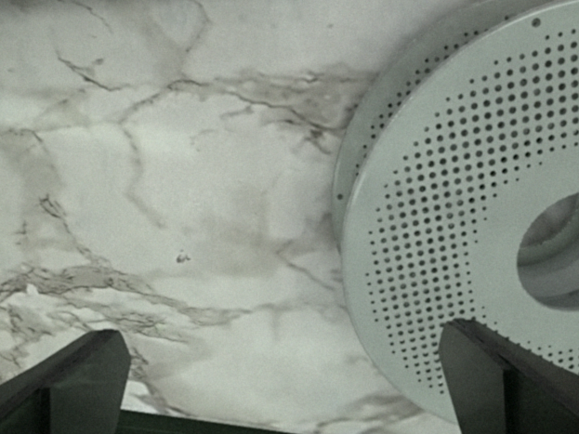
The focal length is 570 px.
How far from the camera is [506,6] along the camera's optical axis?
25.2cm

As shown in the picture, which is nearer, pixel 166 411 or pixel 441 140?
pixel 441 140

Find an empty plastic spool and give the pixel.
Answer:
[518,159]

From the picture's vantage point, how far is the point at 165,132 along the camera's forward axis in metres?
0.279

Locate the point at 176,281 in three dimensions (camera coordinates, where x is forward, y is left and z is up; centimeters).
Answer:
(31.0, 6.1, -3.5)

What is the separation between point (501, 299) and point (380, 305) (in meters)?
0.052

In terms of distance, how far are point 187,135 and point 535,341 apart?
0.187 metres

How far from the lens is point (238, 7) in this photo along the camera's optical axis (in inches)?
10.11

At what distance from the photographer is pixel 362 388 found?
33.8cm

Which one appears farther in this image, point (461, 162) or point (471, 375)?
point (461, 162)

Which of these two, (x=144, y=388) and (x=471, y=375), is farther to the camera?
(x=144, y=388)

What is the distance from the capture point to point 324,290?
0.312m

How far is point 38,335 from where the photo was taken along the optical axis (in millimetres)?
323

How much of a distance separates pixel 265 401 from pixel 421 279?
15.4cm

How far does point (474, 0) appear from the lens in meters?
0.255

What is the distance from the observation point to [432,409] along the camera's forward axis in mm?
260

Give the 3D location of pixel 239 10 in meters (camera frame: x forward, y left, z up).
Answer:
(0.257, 0.022, 0.091)

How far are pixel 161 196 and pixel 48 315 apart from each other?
0.097m
